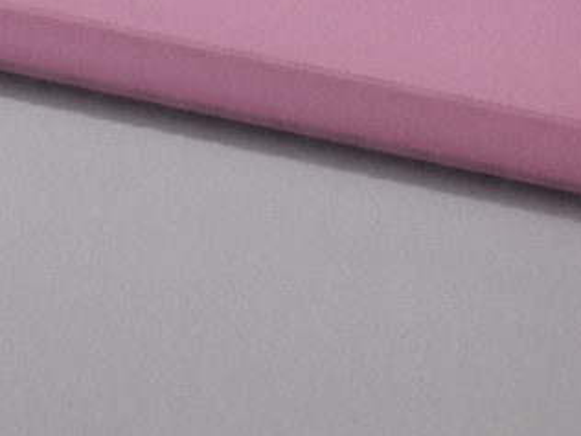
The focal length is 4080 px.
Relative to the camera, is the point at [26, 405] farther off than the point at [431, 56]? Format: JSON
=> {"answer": false}
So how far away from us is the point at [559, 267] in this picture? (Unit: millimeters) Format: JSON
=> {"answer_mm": 481}
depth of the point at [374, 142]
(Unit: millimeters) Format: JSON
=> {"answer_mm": 504}
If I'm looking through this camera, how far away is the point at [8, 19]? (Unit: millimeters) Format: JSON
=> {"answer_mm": 517}
